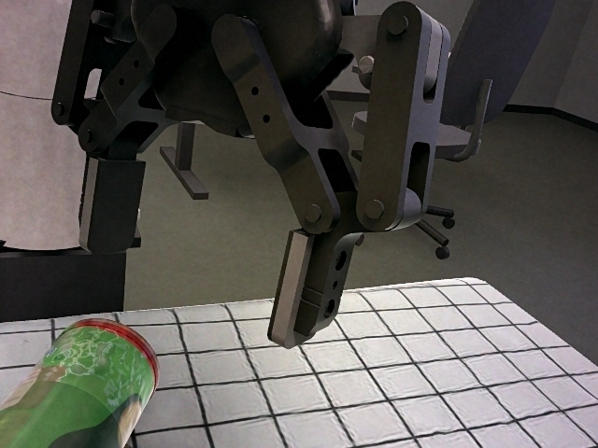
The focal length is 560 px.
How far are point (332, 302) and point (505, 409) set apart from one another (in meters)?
0.332

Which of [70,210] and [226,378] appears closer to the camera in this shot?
[226,378]

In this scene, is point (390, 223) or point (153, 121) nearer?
point (390, 223)

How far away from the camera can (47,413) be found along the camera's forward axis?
0.262 meters

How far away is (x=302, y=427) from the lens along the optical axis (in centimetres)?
38.9

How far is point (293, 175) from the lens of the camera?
164 mm

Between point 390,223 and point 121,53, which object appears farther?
point 121,53

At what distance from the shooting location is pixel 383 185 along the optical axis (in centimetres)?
14.9

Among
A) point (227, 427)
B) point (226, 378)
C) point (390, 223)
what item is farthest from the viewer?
point (226, 378)

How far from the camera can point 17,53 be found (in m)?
0.464

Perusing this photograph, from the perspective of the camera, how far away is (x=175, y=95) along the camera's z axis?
18.7 cm

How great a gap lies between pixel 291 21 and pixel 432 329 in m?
0.422

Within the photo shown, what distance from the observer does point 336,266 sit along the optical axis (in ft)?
0.572

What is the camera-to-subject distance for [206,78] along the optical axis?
0.588ft

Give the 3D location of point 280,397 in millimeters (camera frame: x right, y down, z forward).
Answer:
(-13, 126, 411)

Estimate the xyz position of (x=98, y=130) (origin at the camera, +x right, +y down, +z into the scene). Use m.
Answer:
(-0.073, -0.034, 0.207)

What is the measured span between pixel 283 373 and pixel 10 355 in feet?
0.643

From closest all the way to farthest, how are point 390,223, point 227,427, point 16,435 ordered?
point 390,223 < point 16,435 < point 227,427

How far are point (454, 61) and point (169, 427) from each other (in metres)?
1.845

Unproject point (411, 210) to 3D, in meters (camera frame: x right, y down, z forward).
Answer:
(0.031, -0.004, 0.158)

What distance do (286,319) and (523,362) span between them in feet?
1.334

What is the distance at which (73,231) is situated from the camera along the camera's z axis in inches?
21.17

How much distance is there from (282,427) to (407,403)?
0.105 m
